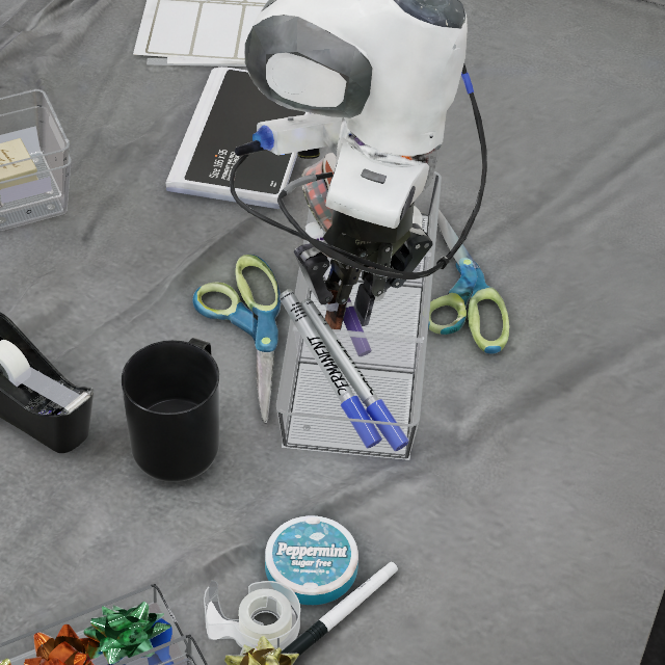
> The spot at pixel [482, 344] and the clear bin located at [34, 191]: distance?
Around 0.47 m
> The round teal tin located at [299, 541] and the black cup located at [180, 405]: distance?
Around 0.17 m
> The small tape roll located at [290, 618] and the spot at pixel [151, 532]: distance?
Around 0.16 m
